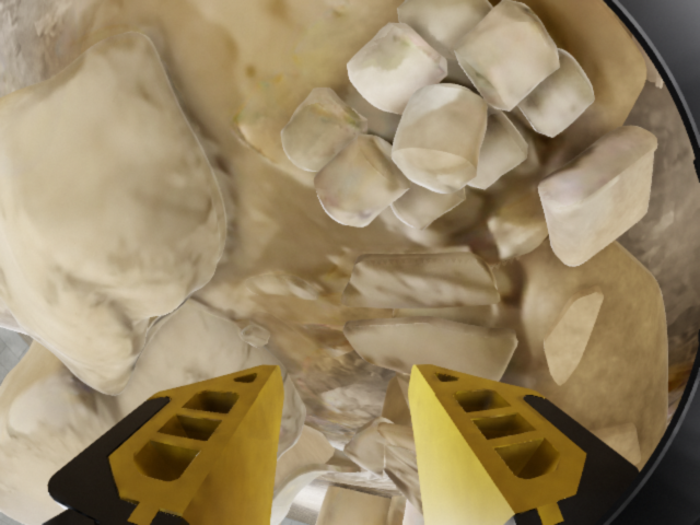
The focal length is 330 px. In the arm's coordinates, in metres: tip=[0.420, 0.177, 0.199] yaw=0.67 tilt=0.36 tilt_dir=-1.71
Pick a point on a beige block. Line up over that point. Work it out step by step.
Beige block: at (599, 213)
Spot straight below the gripper: (400, 194)
Gap right in the picture ≈ 0.118 m
Gap up in the picture ≈ 0.016 m, after correcting for the viewing angle (in raw pixels, the point is below the landing spot)
Picture right, in the arm's axes = (cos(yaw), sin(yaw)) = (cos(0.67), sin(0.67)) = (0.784, 0.621)
Picture up, in the arm's axes = (-sin(yaw), cos(yaw)) = (-0.621, 0.784)
Move = gap right × picture right + gap up × picture up = 0.118 × (0.784, 0.621) + 0.016 × (-0.621, 0.784) = (0.083, 0.086) m
Goal = tip + move = (0.420, 0.177) + (0.083, 0.086) = (0.503, 0.263) m
Length of the move = √(0.083² + 0.086²) = 0.120 m
Lined up before moving (within 0.02 m)? 0.120 ≥ 0.02, so no
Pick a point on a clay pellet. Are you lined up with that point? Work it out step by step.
Clay pellet: at (423, 132)
Spot straight below the gripper: (400, 194)
Gap right in the picture ≈ 0.009 m
Gap up in the picture ≈ 0.047 m
Picture right, in the arm's axes = (cos(yaw), sin(yaw)) = (cos(0.67), sin(0.67)) = (0.784, 0.621)
Picture up, in the arm's axes = (-sin(yaw), cos(yaw)) = (-0.621, 0.784)
Move = gap right × picture right + gap up × picture up = 0.009 × (0.784, 0.621) + 0.047 × (-0.621, 0.784) = (-0.022, 0.042) m
Goal = tip + move = (0.420, 0.177) + (-0.022, 0.042) = (0.398, 0.219) m
Length of the move = √((-0.022)² + 0.042²) = 0.047 m
Lined up (within 0.02 m)? 0.047 ≥ 0.02, so no
